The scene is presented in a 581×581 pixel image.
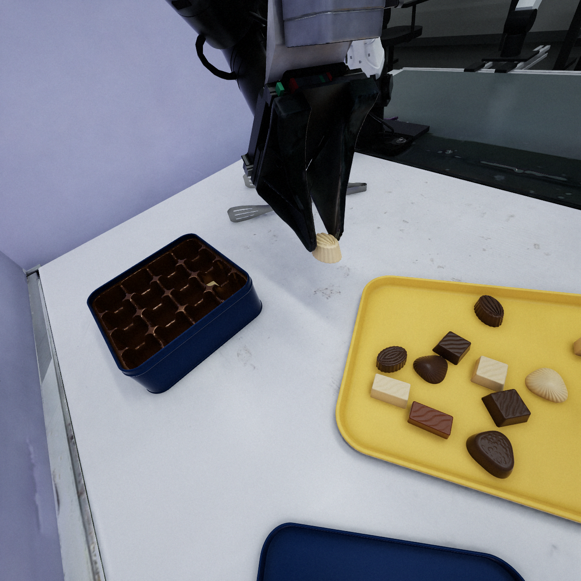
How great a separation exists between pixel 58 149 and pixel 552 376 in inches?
33.78

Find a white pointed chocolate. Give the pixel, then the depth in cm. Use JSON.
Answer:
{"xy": [547, 388], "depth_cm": 25.9}

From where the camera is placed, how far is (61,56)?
517 millimetres

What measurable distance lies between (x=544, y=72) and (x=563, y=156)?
0.501 m

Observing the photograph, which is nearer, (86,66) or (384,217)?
(384,217)

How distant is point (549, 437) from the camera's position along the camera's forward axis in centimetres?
24.6

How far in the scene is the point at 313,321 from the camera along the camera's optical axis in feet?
1.241

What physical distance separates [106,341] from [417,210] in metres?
0.501

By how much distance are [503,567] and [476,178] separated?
53.4 centimetres

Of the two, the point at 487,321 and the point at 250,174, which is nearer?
the point at 250,174

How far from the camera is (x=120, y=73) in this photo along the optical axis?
1.901 feet

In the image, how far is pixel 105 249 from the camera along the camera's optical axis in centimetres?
60.3

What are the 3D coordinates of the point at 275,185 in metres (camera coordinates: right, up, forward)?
(-0.013, 0.093, 0.252)

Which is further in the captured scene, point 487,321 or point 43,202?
point 43,202

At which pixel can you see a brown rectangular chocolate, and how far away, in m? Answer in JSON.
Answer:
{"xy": [431, 415], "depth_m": 0.260}

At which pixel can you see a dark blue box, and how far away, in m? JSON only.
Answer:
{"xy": [228, 317], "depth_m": 0.364}

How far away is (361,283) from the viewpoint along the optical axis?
404 millimetres

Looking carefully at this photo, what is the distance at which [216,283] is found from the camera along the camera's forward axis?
17.27 inches

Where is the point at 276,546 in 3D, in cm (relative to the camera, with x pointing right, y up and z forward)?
(-1.1, -21.1, 23.5)

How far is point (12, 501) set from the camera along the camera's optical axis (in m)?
0.270

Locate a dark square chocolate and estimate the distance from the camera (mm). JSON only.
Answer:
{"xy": [517, 413], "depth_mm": 250}

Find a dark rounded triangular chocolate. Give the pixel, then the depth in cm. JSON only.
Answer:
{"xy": [498, 460], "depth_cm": 22.8}
